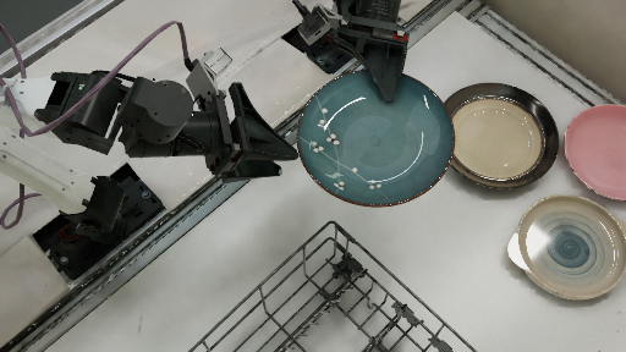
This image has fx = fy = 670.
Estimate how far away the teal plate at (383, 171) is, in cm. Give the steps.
True size ≈ 21.3 cm
Edges: (297, 131), (454, 147)
Apparent size = √((454 − 297)² + (147 − 131)²) = 158 px
Distance = focal length × true size / apparent size = 670 × 21.3 / 158 = 90.3 cm
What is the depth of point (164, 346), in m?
1.10
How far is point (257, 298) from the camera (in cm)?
113.5
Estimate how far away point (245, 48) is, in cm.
136.2
